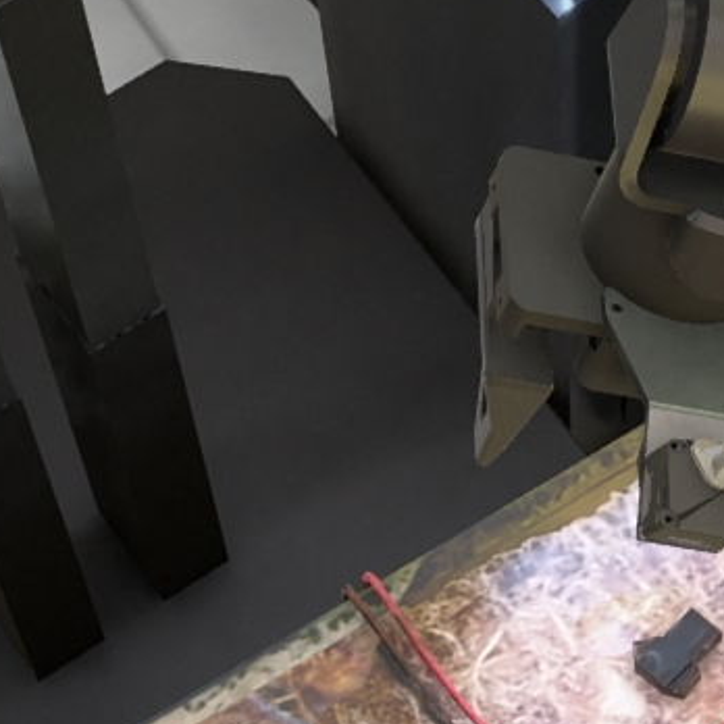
Does the spot at <427, 383> fall at a range of less than 520 cm from the camera? Yes or no? yes
If I'm looking through this camera, how far away is the spot at <244, 213>? 237 cm
What's the distance to the spot at <467, 325> from the camera position? 232 cm
Depth to the spot at <348, 163>, please. 238 cm
What's the camera depth reading for the spot at <473, 408>? 229 cm
what's the real distance the spot at <348, 163> to the spot at <444, 581> 100 cm
I want to know how far the spot at <127, 59> is from the spot at <473, 408>. 57 cm
